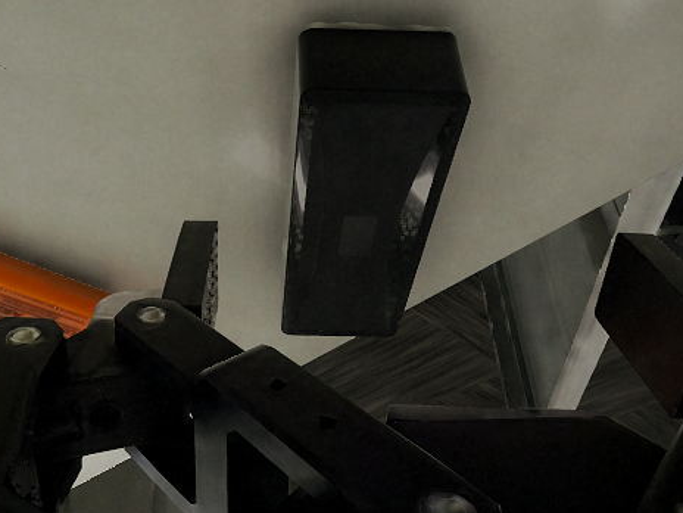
Relative to the spot at pixel <498, 463>, the spot at pixel <379, 285> is further back by 17.5 centimetres.
Comparing how far the spot at pixel <302, 189> and the spot at pixel <119, 445> are from the camera, the nearer is the spot at pixel <119, 445>.
Taking depth into account, the spot at pixel <493, 468> and the black case at <355, 149> are 13.6 centimetres apart.
Of the two, the spot at pixel <493, 468> and the black case at <355, 149>, the one nearest the camera is the spot at pixel <493, 468>.
